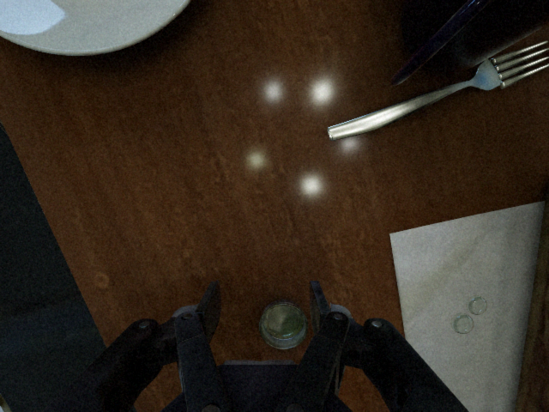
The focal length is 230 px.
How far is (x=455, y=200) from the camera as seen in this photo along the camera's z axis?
0.205 m

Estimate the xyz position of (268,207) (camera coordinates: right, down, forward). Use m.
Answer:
(-0.005, 0.001, 0.206)

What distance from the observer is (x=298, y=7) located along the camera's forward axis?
7.33 inches

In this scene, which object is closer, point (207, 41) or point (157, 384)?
point (207, 41)

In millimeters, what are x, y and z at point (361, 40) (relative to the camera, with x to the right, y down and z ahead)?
(71, -134, 189)

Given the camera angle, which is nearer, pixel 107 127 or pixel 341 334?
pixel 341 334

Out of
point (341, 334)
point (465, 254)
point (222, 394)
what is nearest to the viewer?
point (222, 394)

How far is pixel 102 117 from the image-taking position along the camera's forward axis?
19.6 centimetres

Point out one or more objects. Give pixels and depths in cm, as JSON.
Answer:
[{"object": "metal fork", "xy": [403, 109], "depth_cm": 18.6}, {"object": "small round disc", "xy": [280, 325], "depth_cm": 21.6}, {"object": "small clear disc", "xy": [474, 301], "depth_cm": 20.7}]

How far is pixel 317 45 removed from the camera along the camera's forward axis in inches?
7.47

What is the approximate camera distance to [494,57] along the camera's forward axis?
189mm

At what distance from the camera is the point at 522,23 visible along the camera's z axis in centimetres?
12.8

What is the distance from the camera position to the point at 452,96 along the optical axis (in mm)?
195

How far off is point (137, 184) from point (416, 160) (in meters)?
0.242

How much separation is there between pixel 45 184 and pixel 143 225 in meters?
0.090

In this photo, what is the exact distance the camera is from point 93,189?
204mm

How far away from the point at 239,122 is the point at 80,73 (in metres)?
0.136

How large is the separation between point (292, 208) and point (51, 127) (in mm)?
216
